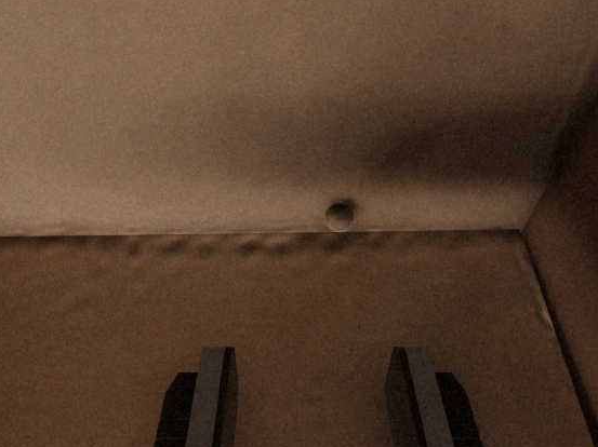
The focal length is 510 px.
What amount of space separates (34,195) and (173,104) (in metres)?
0.066

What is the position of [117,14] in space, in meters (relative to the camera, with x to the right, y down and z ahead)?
(-0.045, -0.051, 0.122)

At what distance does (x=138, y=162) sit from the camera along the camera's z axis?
160mm

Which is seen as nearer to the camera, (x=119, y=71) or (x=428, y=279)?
(x=119, y=71)

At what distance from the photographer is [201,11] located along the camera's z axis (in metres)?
0.122

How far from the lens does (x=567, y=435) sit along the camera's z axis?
0.148 metres

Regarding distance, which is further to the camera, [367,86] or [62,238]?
[62,238]

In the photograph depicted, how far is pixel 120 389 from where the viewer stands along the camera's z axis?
15.5cm

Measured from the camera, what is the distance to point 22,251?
18.3 centimetres

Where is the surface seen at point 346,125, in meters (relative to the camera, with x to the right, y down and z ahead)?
(0.014, -0.029, 0.150)

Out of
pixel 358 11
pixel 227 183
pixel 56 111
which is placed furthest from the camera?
pixel 227 183

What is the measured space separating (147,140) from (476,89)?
97 mm

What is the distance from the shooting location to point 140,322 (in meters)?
0.168

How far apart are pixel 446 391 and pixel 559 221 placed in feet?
0.282

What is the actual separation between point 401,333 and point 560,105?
0.274ft

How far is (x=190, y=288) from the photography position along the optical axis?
0.175m

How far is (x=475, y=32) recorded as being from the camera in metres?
0.129
